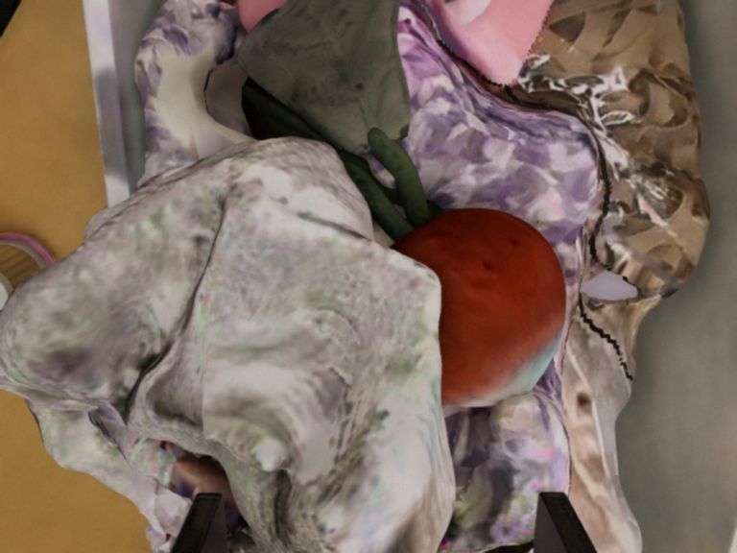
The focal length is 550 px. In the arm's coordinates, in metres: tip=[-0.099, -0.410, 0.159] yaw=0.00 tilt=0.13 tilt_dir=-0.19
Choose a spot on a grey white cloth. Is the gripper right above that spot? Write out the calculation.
Grey white cloth: at (283, 274)
Going straight down, the gripper lands at: (358, 388)
Error right in the picture ≈ -0.027 m
Error up in the picture ≈ 0.058 m
Picture right, in the arm's axes = (cos(yaw), sin(yaw)) = (cos(0.00), sin(0.00)) = (1.000, 0.000)
Picture up, in the arm's axes = (-sin(yaw), cos(yaw)) = (0.000, 1.000)
Move = error right × picture right + error up × picture up = -0.027 × (1.000, 0.000) + 0.058 × (0.000, 1.000) = (-0.027, 0.058) m
Target = tip + move = (-0.099, -0.410) + (-0.027, 0.058) = (-0.126, -0.352) m
Distance to move = √((-0.027)² + 0.058²) = 0.064 m
Lined up (within 0.02 m)? 0.064 ≥ 0.02, so no
